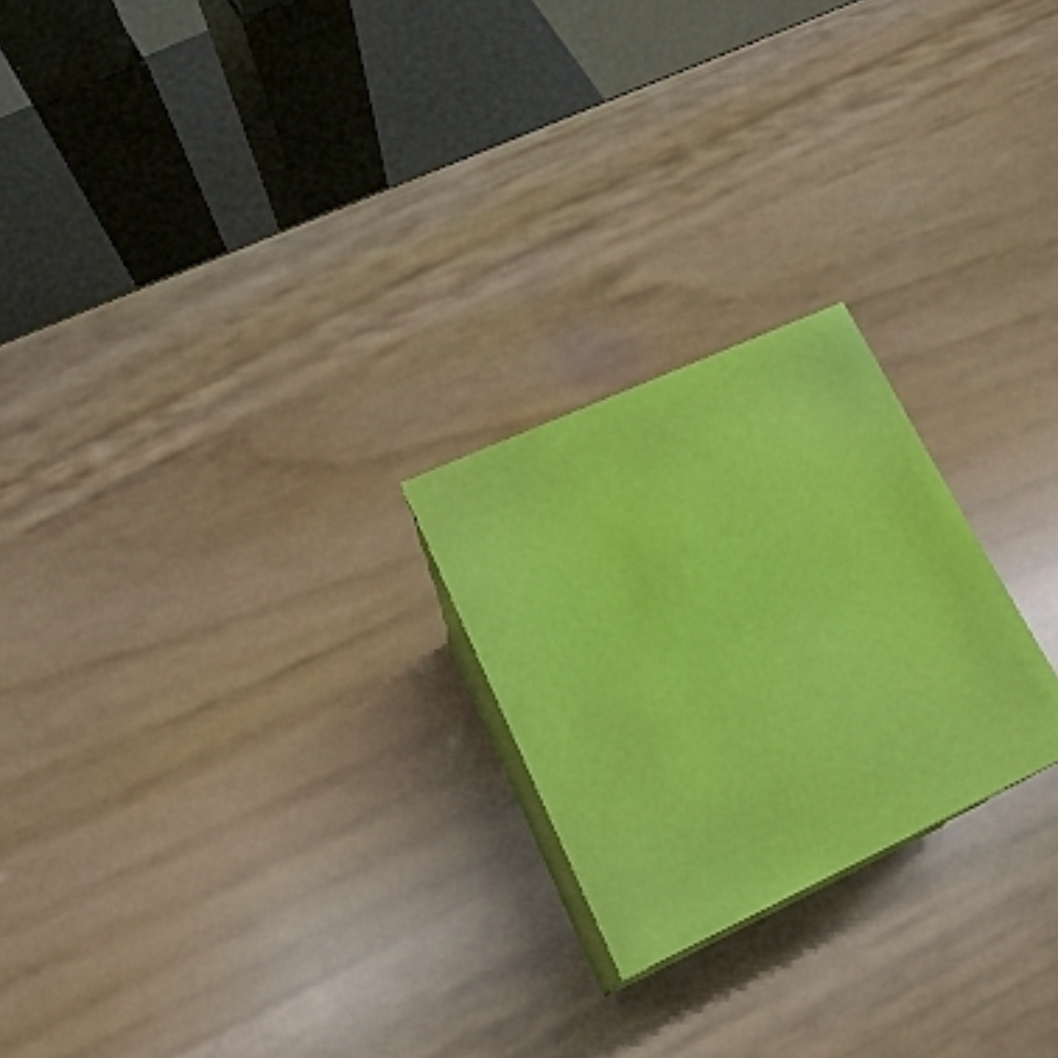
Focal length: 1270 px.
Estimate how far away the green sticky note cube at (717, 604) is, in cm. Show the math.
Physical span ≈ 5.5 cm
Edge pixels: (613, 396), (851, 872)
Span in pixels = √((851 - 613)² + (872 - 396)²) = 532 px
Depth = focal length · physical span / span in pixels = 1270 · 5.5 / 532 = 13.1 cm
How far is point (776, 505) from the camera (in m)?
0.13
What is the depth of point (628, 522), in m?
0.13
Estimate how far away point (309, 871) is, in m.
0.17
